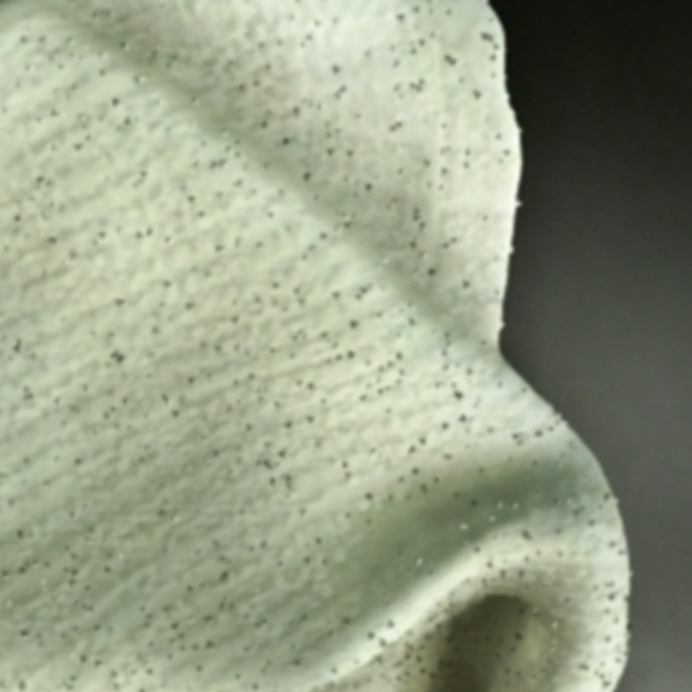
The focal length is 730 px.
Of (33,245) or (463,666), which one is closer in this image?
(33,245)

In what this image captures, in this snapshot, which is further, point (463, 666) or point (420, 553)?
point (463, 666)

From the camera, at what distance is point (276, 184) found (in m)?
0.104

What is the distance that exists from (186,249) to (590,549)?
0.282 feet

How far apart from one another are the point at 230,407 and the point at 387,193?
4.3 centimetres

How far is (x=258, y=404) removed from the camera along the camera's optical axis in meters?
0.115

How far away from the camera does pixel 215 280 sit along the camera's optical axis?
0.354ft

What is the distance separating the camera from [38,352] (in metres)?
0.104

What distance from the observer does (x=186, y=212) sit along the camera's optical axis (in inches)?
4.01

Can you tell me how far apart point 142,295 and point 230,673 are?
0.062m

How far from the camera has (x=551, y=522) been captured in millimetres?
122

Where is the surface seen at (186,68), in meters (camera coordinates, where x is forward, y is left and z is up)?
(0.103, 0.023, 0.042)

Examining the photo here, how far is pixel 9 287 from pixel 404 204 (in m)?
0.064

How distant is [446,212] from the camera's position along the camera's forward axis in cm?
11.7

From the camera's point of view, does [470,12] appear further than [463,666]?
No

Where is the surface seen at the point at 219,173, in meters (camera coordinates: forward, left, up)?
(0.099, 0.017, 0.024)

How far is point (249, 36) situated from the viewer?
0.099 meters
